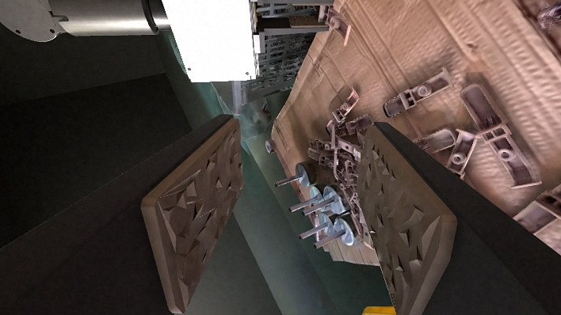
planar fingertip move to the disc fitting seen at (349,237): Right 89 mm, then down 293 mm
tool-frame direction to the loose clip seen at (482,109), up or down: Down
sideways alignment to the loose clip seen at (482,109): Right 163 mm
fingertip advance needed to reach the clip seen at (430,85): 196 mm
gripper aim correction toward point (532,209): Right 206 mm, then down 98 mm
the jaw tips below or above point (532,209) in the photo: Above
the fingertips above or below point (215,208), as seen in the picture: Above
